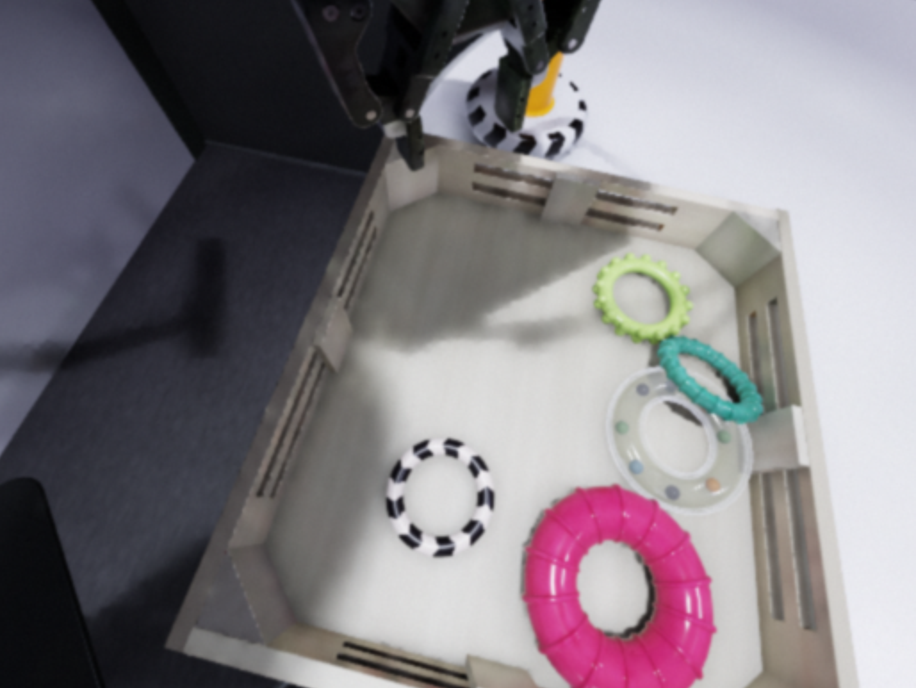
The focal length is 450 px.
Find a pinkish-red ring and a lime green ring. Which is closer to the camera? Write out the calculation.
Pinkish-red ring: at (665, 655), depth ~ 20.5 cm
Lime green ring: at (665, 330), depth ~ 29.7 cm
Compare the depths: 20.5 < 29.7
Closer to the camera: pinkish-red ring
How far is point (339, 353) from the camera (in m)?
0.276
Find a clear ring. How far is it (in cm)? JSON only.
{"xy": [626, 417], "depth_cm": 25.8}
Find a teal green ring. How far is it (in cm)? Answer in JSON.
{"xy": [744, 416], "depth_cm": 25.0}
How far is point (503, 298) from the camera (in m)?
0.313
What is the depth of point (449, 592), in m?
0.232
